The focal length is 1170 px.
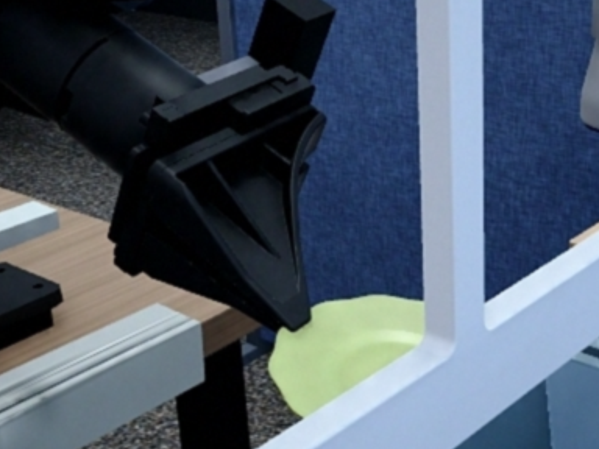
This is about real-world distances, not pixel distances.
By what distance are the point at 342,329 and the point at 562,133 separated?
2.835ft

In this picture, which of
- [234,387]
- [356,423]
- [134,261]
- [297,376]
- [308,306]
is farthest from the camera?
[234,387]

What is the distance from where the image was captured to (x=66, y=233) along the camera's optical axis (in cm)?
86.0

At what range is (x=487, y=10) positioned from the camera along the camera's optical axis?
1.28 meters

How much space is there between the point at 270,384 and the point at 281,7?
118.6 cm

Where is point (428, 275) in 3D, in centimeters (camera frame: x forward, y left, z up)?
(17.3, -1.9, -0.8)

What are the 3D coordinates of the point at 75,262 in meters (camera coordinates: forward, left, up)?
(0.809, 0.153, -0.026)

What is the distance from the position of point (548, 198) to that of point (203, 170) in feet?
2.92

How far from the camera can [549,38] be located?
123.9 centimetres

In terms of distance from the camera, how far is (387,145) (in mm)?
1451

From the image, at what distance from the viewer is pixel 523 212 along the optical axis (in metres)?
1.34

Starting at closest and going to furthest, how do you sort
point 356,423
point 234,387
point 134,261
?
1. point 356,423
2. point 134,261
3. point 234,387

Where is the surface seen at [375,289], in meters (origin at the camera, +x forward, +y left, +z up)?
(1.549, -0.100, -0.086)

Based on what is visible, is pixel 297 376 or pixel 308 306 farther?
pixel 308 306

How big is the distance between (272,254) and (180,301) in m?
0.28

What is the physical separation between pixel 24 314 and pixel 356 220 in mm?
869

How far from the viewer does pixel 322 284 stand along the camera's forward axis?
1.62 metres

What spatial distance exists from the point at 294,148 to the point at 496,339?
35.3cm

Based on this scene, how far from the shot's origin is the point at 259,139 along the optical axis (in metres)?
0.50

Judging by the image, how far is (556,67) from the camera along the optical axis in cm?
124.5

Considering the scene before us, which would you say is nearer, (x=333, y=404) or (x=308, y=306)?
(x=333, y=404)

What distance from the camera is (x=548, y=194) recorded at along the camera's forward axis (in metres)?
1.31

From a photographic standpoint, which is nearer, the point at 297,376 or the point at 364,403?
the point at 364,403
